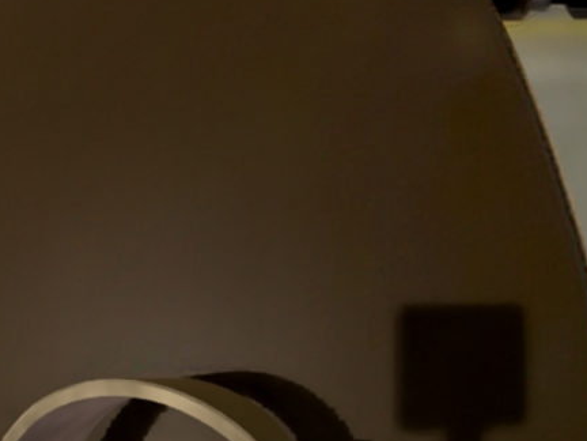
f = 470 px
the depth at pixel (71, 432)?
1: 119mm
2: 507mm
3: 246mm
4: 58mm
1
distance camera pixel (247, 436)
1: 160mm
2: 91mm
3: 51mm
2
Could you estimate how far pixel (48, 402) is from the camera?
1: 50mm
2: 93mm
2
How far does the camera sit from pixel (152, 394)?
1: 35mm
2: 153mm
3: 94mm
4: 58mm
3
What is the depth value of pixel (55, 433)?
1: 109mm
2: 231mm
1
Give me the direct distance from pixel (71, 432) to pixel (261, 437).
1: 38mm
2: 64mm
2
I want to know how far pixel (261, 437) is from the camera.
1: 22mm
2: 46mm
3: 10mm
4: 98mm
4
